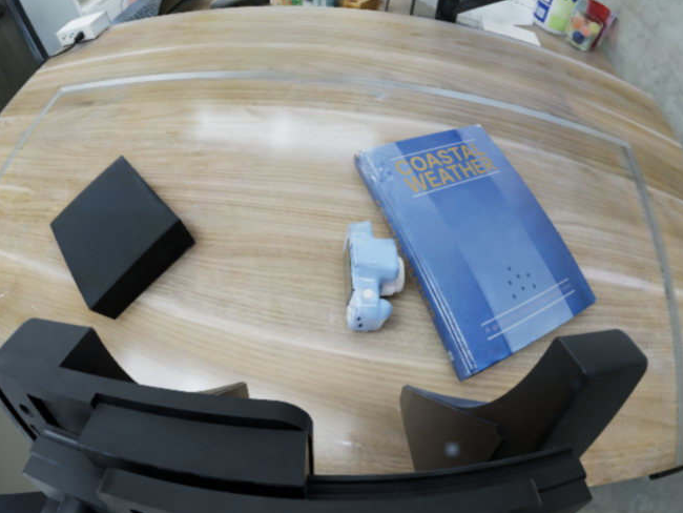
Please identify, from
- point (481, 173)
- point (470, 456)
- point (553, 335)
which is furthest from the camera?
point (481, 173)

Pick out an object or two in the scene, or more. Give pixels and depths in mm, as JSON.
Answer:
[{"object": "clear cup", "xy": [581, 26], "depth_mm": 625}, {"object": "blue book", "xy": [489, 265], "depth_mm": 295}, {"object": "black rectangular block", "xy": [115, 209], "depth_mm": 313}, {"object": "white power strip box", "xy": [67, 37], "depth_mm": 543}]

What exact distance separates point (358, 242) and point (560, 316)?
20.1cm

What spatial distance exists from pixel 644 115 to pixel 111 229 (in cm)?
90.7

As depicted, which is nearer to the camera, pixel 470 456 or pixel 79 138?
pixel 470 456

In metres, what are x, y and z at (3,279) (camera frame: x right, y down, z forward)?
(-0.436, 0.033, 0.296)

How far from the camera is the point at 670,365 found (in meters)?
0.27

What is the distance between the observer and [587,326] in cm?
29.2

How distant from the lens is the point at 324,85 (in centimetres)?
43.6

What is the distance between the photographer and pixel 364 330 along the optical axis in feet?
0.93

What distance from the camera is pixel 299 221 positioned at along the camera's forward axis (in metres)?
0.34

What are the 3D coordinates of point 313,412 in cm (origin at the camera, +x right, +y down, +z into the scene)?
(-2.1, 12.6, 26.0)

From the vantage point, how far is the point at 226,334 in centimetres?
28.6

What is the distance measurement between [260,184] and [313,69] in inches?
8.77

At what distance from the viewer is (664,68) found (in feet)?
1.54

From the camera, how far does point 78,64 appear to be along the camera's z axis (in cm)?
51.2

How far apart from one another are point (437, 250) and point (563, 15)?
35.45 inches

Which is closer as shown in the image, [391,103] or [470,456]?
[470,456]
